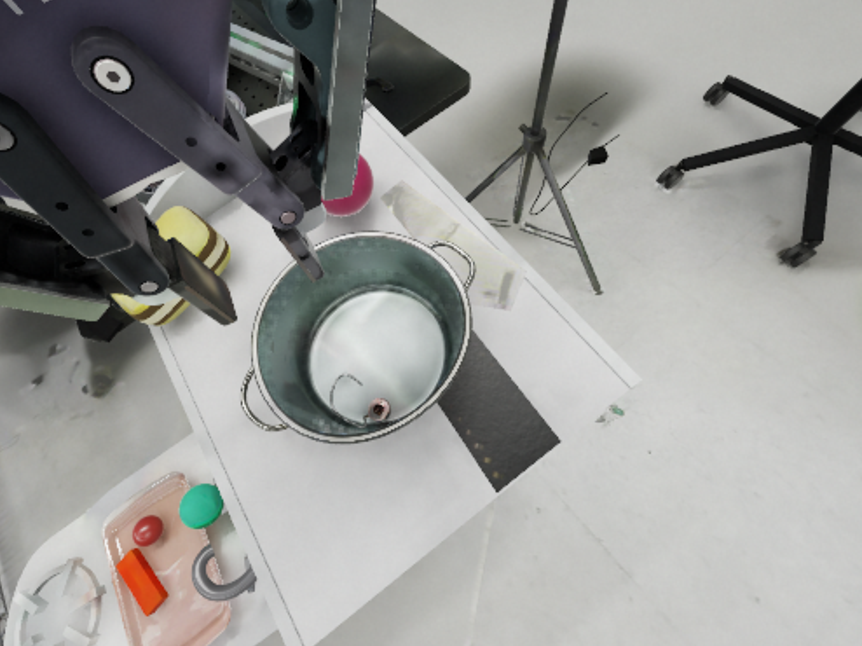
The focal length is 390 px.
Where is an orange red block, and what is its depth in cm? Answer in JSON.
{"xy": [140, 587], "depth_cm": 54.1}
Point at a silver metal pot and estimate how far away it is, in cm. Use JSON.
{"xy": [337, 320], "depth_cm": 27.2}
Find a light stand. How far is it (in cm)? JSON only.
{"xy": [536, 130], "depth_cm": 88.7}
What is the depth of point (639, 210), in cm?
116.7
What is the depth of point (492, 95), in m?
1.457
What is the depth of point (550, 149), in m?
1.313
